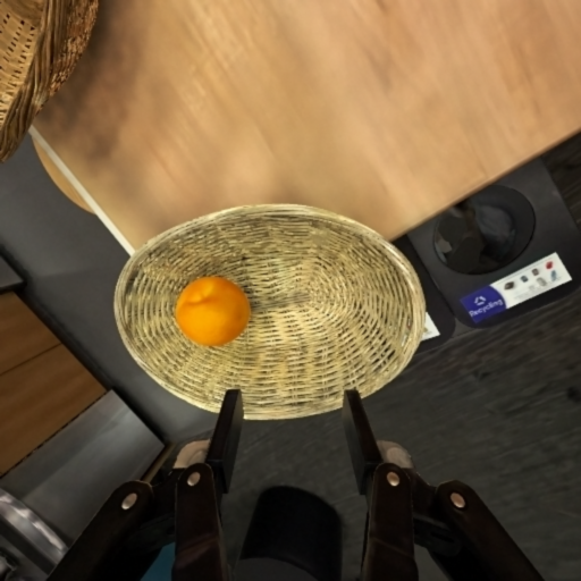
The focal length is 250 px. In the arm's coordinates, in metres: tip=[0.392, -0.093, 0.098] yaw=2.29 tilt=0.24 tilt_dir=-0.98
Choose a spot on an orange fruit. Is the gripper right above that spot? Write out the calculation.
Orange fruit: at (196, 313)
Going straight down, the gripper lands at: (317, 315)
Offset right in the picture ≈ -0.080 m
Offset up in the picture ≈ 0.020 m
Picture right, in the arm's axes = (cos(yaw), sin(yaw)) = (cos(2.29), sin(2.29)) = (-0.659, 0.752)
Picture up, in the arm's axes = (-sin(yaw), cos(yaw)) = (-0.752, -0.659)
Move = offset right * picture right + offset up * picture up = -0.080 * (-0.659, 0.752) + 0.020 * (-0.752, -0.659) = (0.038, -0.073) m
Target = tip + move = (0.392, -0.093) + (0.038, -0.073) = (0.430, -0.166) m
Length of the move = sqrt(0.038^2 + (-0.073)^2) = 0.082 m
Lined up (within 0.02 m)? 0.082 >= 0.02, so no
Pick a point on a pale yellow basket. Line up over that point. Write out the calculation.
Pale yellow basket: at (333, 237)
Going straight down, the gripper lands at: (317, 315)
Offset right in the picture ≈ 0.012 m
Offset up in the picture ≈ 0.075 m
Picture right, in the arm's axes = (cos(yaw), sin(yaw)) = (cos(2.29), sin(2.29)) = (-0.659, 0.752)
Picture up, in the arm's axes = (-sin(yaw), cos(yaw)) = (-0.752, -0.659)
Move = offset right * picture right + offset up * picture up = 0.012 * (-0.659, 0.752) + 0.075 * (-0.752, -0.659) = (-0.064, -0.040) m
Target = tip + move = (0.392, -0.093) + (-0.064, -0.040) = (0.328, -0.133) m
Length of the move = sqrt((-0.064)^2 + (-0.040)^2) = 0.075 m
Already lined up (within 0.02 m)? 0.075 >= 0.02, so no
